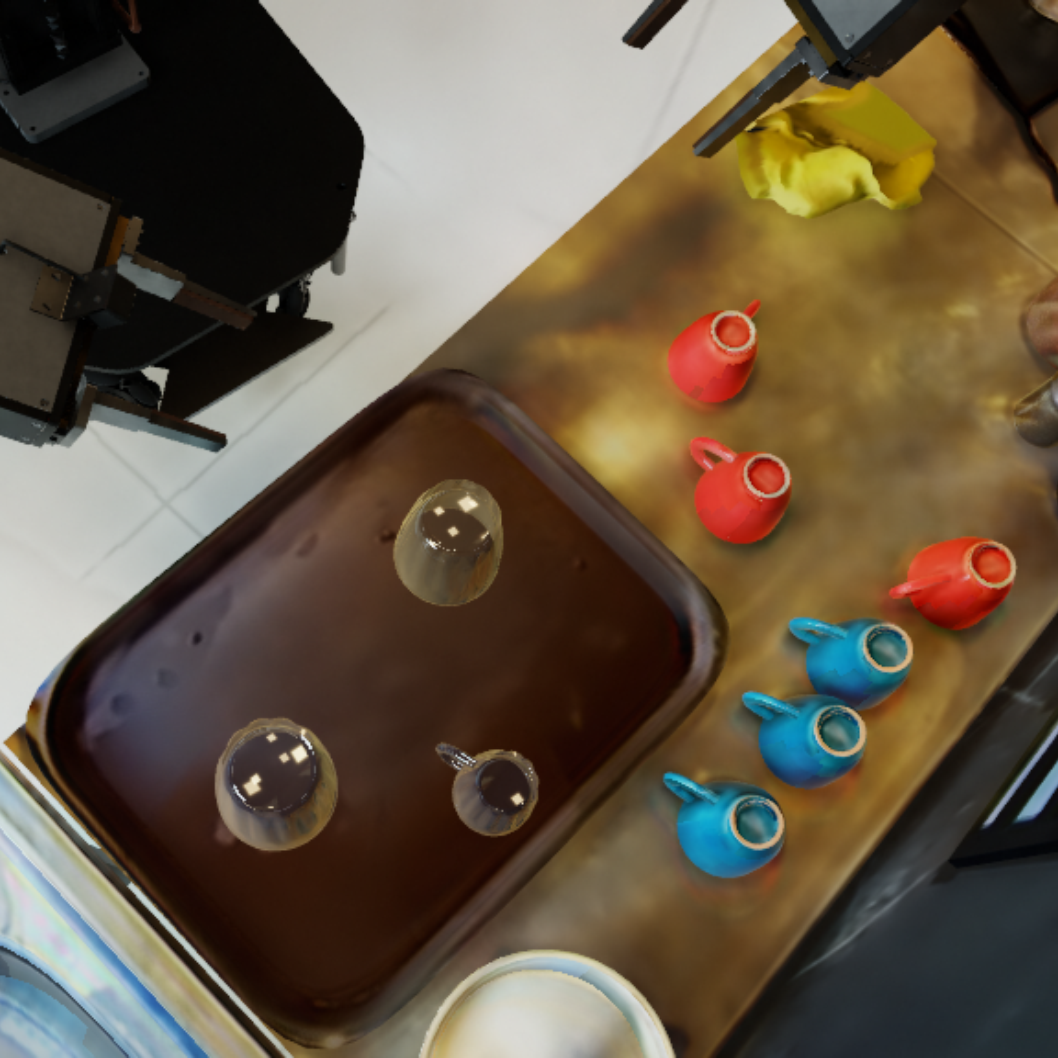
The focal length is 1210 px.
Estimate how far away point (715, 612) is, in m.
0.83
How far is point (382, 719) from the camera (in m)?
0.81
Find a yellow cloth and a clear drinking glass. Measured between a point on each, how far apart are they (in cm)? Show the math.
Yellow cloth: at (836, 129), depth ≈ 95.6 cm
Clear drinking glass: at (461, 564), depth ≈ 77.2 cm
Difference across the image ≈ 45.2 cm
Depth difference = 95.6 - 77.2 = 18.4 cm
Straight-line distance = sqrt(difference across the image^2 + depth difference^2) = sqrt(45.2^2 + 18.4^2) = 48.8 cm
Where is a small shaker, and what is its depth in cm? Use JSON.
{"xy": [1033, 406], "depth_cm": 90.0}
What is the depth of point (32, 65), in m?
1.41
